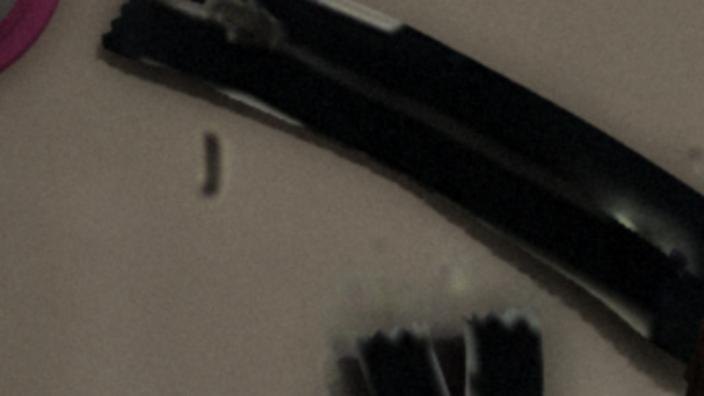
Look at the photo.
The spot at (600, 191) is at a depth of 30.6 centimetres.
Relative to the camera, the zipper located at (631, 220) sits at a depth of 30.3 centimetres.
Between the zipper located at (631, 220) and the spot at (686, 347), the distance is 2.9 centimetres.
From the viewpoint of this photo, the spot at (423, 148) is 31.3 centimetres away.
The image puts the spot at (686, 347) at a depth of 29.7 centimetres.
As the crow flies, the spot at (423, 148) to the spot at (493, 181) is 1.7 centimetres.
In camera coordinates, the spot at (534, 224) has a depth of 30.6 centimetres.
